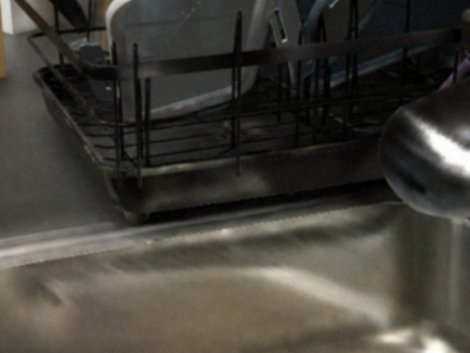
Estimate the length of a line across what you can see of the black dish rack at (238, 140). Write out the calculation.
Real span ≈ 37.4 cm
Opposite edges: (46, 105), (457, 71)
Apparent span = √((457 - 46)² + (105 - 71)²) = 412 px
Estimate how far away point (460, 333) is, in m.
0.70
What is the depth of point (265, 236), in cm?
67.6
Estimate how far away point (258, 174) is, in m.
0.67
